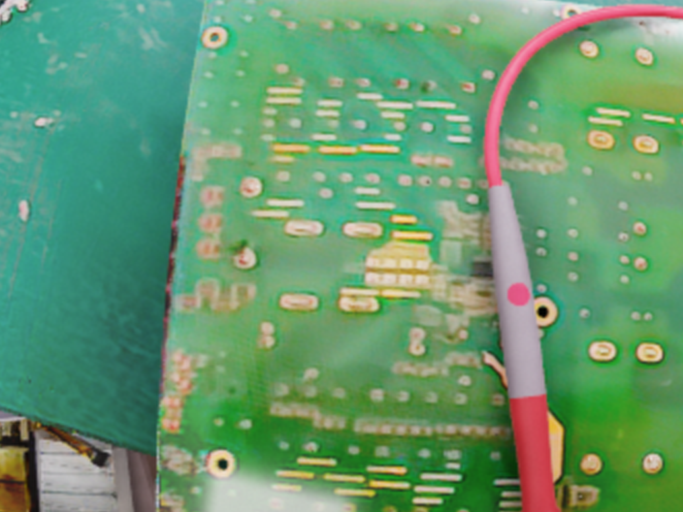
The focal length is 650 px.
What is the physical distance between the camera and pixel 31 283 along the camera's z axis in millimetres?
217

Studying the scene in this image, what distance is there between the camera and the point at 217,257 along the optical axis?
17.3 centimetres

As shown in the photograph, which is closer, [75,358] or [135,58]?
[75,358]

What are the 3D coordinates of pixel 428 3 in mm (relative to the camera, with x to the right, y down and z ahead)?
(25, -76, 184)

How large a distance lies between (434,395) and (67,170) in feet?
0.510

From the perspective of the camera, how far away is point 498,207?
16.2 cm

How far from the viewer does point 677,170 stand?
0.553 feet

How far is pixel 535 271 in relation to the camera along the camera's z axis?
0.166 m

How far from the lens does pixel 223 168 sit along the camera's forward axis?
0.178 meters

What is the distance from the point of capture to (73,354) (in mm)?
210

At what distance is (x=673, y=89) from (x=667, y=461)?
0.358 ft

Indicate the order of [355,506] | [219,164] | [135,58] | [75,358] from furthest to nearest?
[135,58]
[75,358]
[219,164]
[355,506]

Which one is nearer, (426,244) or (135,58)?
(426,244)

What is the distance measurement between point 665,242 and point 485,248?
5.2 centimetres

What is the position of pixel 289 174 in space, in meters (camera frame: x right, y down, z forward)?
(-0.014, -0.022, 0.176)

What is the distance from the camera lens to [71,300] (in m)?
0.214

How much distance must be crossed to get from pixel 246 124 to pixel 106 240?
73 mm
